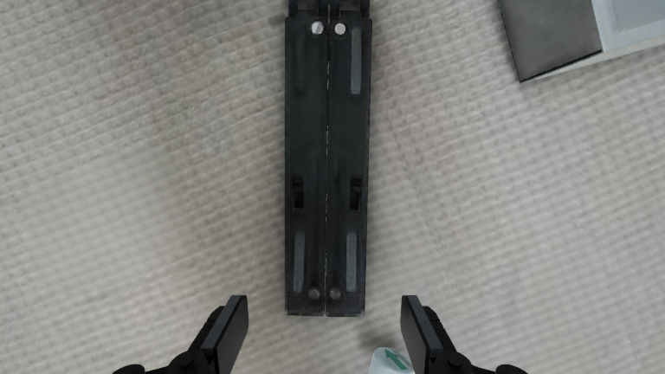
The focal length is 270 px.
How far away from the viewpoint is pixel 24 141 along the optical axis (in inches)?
8.25

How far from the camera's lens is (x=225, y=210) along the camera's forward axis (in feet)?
0.71

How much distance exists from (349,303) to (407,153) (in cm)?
12.3

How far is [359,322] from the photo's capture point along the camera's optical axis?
0.735 feet

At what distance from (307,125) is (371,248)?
108mm

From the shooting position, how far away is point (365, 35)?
7.51 inches

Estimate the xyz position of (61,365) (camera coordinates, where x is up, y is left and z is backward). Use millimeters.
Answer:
(-147, 222, -225)

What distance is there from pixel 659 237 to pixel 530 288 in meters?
0.11

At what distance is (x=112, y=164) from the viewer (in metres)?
0.21

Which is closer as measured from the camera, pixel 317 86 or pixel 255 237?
pixel 317 86

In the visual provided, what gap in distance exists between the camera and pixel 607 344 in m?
0.23

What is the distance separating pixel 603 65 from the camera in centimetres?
21.1

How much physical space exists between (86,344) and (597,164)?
437 mm

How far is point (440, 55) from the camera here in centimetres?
21.0

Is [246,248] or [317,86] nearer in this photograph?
[317,86]

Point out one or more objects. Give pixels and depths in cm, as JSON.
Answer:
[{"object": "black folding stand", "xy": [348, 87], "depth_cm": 19.3}]

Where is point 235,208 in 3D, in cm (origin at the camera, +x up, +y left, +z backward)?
(-1.7, 7.7, -21.7)
